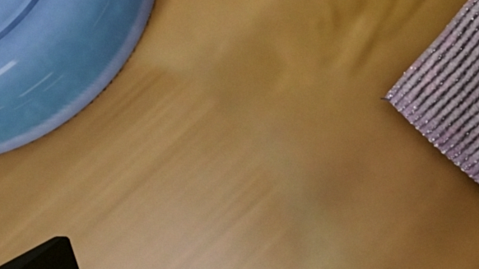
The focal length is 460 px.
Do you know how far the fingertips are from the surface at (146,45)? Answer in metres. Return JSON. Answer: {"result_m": 0.203}
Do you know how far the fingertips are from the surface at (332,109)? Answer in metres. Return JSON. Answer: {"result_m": 0.166}
